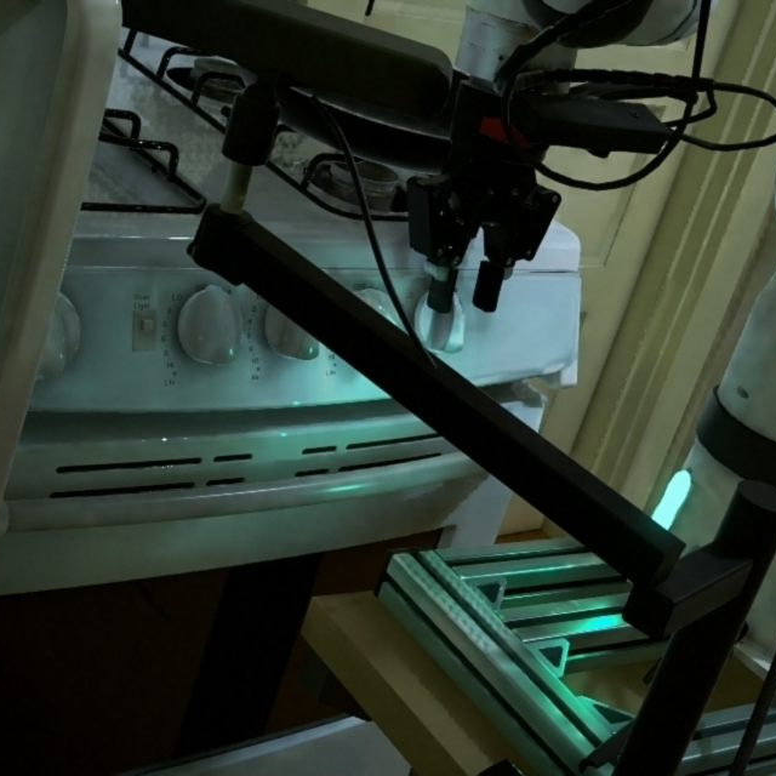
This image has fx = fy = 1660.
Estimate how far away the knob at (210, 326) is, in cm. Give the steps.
Actual size ≈ 5.5 cm
Edge pixels: (210, 285), (210, 363)
Size in the image = 363 − 285 = 78 px
Depth = focal length × actual size / size in the image = 1660 × 5.5 / 78 = 117.1 cm
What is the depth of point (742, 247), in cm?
271.1
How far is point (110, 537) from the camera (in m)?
1.18
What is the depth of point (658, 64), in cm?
253.0
